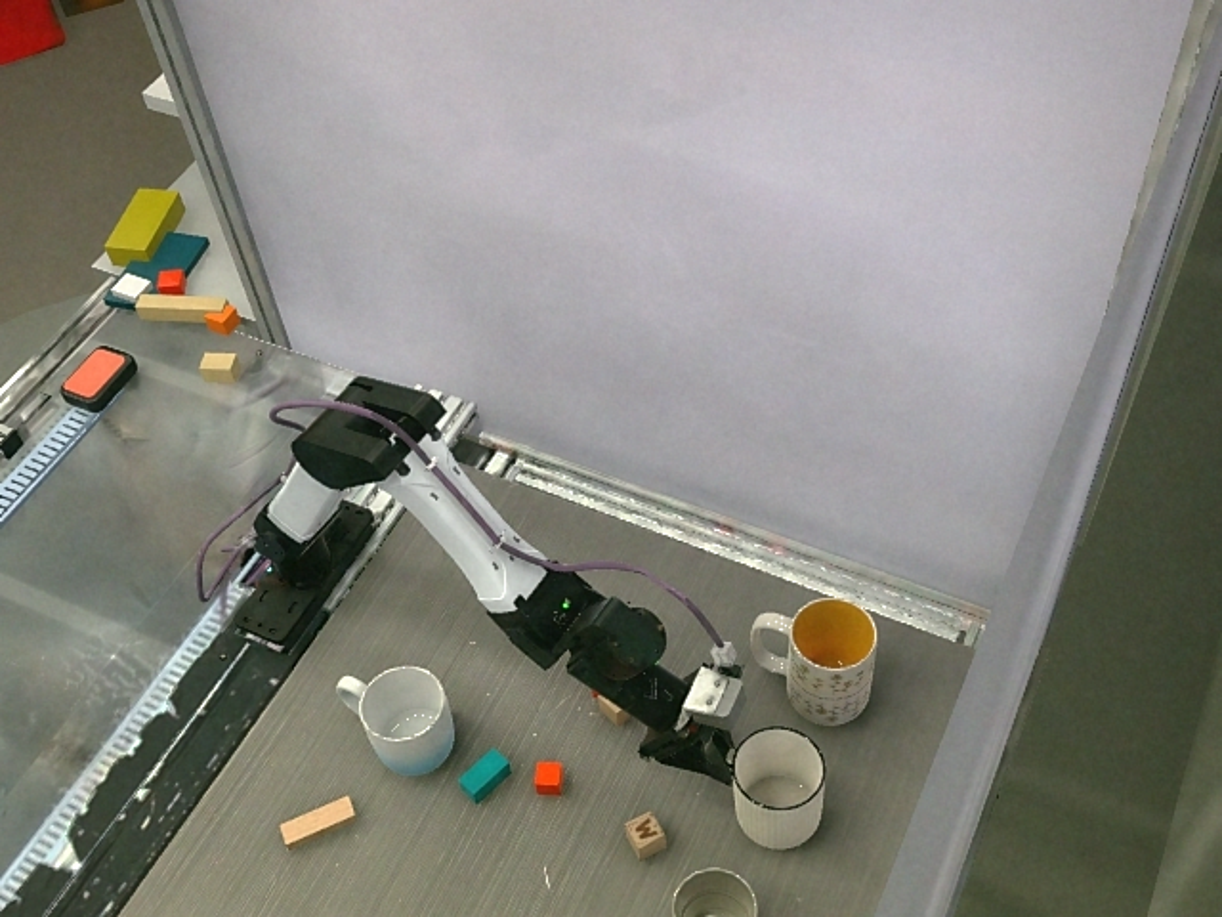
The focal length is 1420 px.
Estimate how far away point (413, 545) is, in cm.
168.4
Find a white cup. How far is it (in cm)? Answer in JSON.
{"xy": [783, 778], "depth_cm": 145.3}
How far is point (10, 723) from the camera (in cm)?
156.4
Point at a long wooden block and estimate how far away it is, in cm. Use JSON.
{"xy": [319, 816], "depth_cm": 145.6}
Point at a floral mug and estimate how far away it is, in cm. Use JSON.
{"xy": [816, 631], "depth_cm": 149.8}
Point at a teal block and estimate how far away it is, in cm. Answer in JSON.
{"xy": [480, 784], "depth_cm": 145.5}
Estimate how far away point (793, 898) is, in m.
1.382
